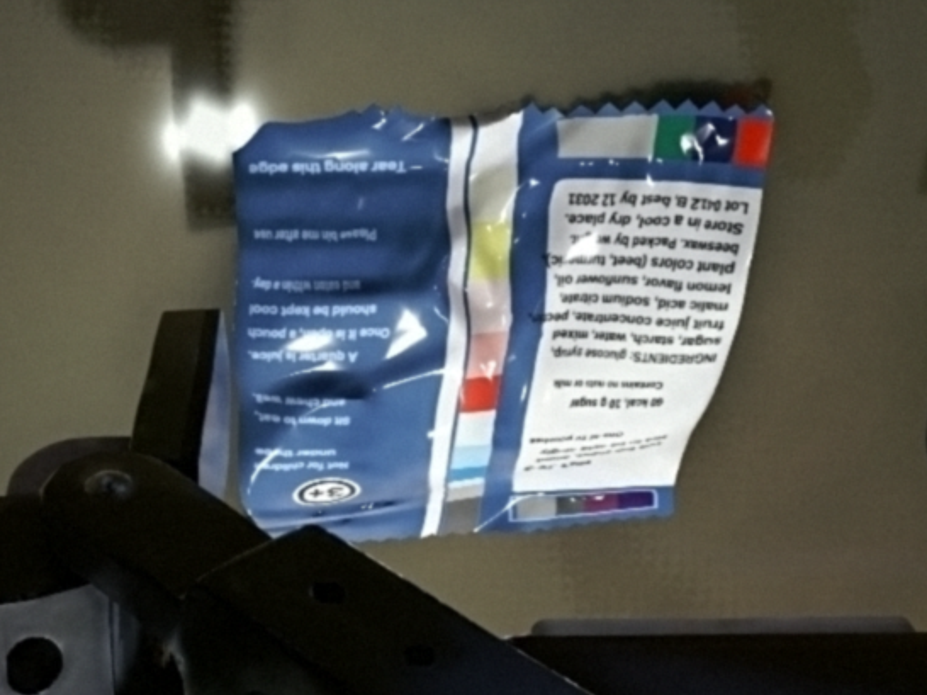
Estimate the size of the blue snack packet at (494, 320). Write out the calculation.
Actual span ≈ 6.5 cm
Edges: (232, 325), (739, 316)
Span in the image = √((739 − 232)² + (325 − 316)²) = 507 px
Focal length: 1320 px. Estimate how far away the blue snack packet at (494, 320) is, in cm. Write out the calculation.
Distance = focal length × actual span ÷ span in the image = 1320 × 6.5 ÷ 507 = 16.9 cm
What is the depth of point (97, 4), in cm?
14.9
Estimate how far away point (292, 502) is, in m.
0.193
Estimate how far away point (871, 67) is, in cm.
16.0
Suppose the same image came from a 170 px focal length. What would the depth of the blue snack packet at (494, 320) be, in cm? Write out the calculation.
Distance = focal length × actual span ÷ span in the image = 170 × 6.5 ÷ 507 = 2.2 cm
